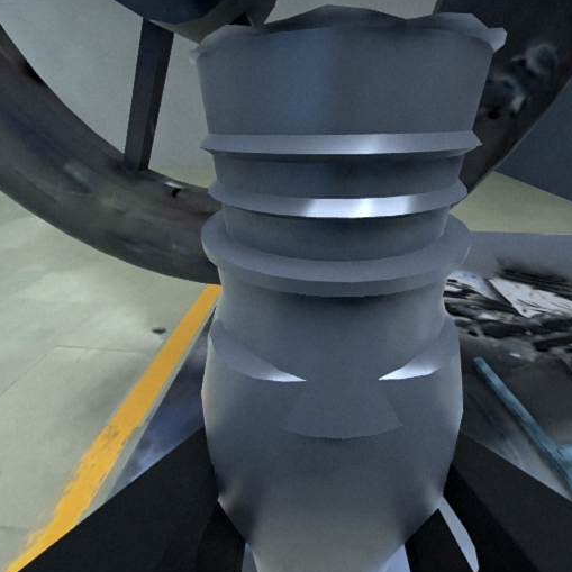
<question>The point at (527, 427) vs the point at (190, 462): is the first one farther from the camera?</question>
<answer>yes</answer>
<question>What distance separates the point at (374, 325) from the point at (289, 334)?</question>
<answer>approx. 0.012 m</answer>
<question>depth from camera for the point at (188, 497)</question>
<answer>approx. 0.047 m</answer>
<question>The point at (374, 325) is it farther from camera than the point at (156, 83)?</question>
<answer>no</answer>
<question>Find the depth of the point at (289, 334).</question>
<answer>approx. 0.036 m</answer>
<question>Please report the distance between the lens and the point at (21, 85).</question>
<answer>approx. 0.253 m</answer>
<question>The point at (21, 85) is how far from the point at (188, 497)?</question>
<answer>approx. 0.373 m</answer>
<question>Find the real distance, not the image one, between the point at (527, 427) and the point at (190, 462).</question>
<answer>approx. 0.298 m</answer>
